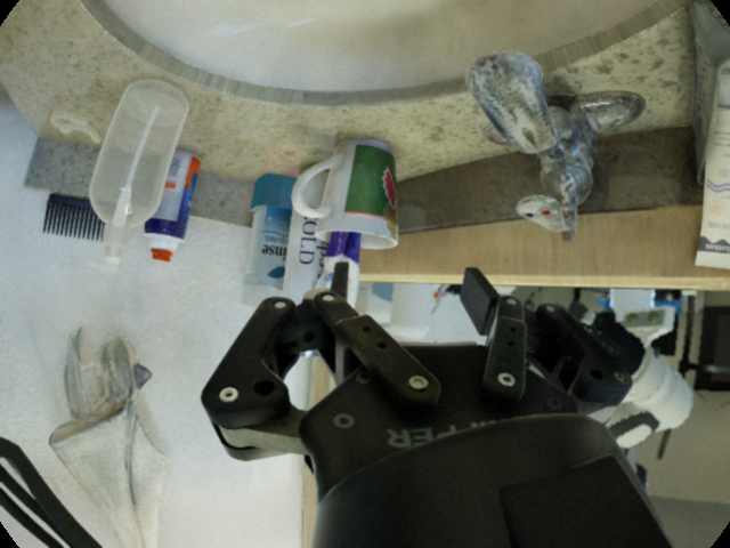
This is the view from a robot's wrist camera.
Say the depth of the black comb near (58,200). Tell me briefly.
0.274m from the camera.
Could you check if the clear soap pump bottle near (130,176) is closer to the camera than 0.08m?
no
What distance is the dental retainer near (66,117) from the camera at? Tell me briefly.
That's 0.198m.
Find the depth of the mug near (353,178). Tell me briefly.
About 0.298m from the camera.
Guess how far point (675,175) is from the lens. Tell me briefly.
0.151m, roughly.
